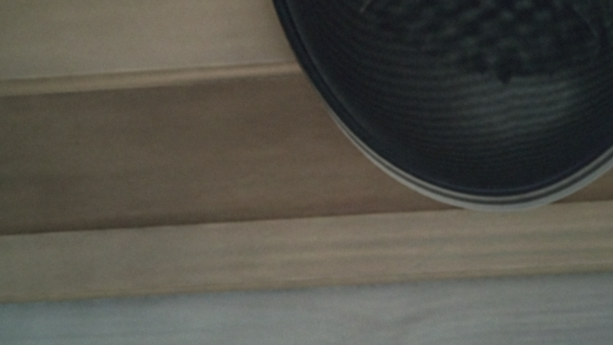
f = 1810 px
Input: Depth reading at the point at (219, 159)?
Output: Roughly 23.1 inches.
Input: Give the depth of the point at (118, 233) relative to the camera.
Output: Depth: 22.7 inches.
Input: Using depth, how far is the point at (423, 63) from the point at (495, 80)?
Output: The distance is about 0.5 inches.
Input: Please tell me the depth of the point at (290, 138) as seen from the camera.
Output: Roughly 23.1 inches from the viewpoint.
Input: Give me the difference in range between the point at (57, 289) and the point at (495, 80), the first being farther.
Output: 9.7 inches farther.
